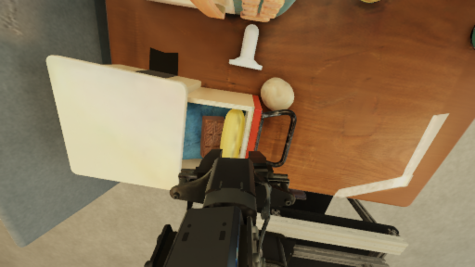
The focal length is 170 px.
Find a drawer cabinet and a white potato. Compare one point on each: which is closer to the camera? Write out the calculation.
Drawer cabinet: at (132, 128), depth ≈ 20.4 cm
White potato: at (278, 93), depth ≈ 24.6 cm
Depths: 20.4 < 24.6
Closer to the camera: drawer cabinet
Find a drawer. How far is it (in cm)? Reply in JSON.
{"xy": [250, 126], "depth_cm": 21.5}
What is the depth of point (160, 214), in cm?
131.3
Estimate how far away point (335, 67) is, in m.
0.261
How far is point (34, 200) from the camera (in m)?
0.240
